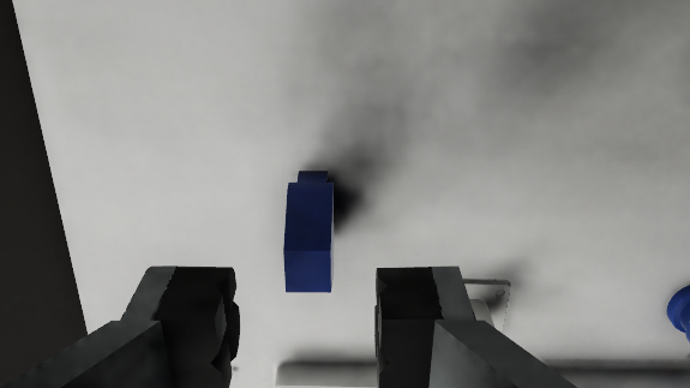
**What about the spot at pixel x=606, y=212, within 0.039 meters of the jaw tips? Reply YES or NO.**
NO

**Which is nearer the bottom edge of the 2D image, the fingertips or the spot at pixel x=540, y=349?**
the spot at pixel x=540, y=349

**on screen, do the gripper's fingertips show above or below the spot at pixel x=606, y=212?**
below

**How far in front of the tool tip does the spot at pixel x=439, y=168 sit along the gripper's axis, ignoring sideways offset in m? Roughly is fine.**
0.03 meters

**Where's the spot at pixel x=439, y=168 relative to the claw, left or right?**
right

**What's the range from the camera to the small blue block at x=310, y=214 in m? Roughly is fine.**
0.12 meters

